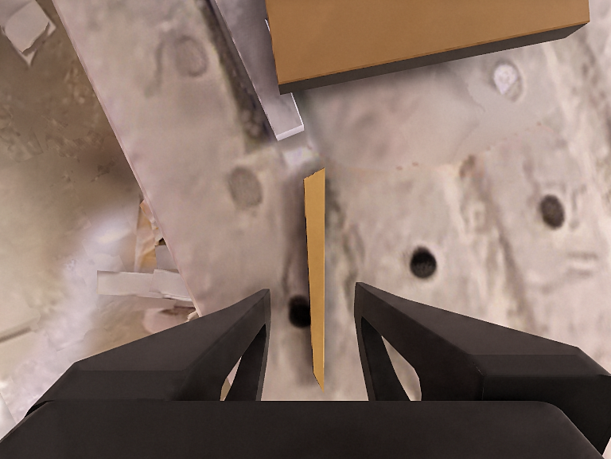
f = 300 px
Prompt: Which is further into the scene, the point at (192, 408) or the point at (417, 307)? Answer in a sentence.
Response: Of the pair the point at (192, 408) and the point at (417, 307), the one farther out is the point at (417, 307).

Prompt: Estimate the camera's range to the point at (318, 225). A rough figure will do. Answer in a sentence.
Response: The picture puts the point at (318, 225) at a depth of 0.13m.

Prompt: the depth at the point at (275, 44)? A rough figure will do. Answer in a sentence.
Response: The range from the camera to the point at (275, 44) is 0.10m.

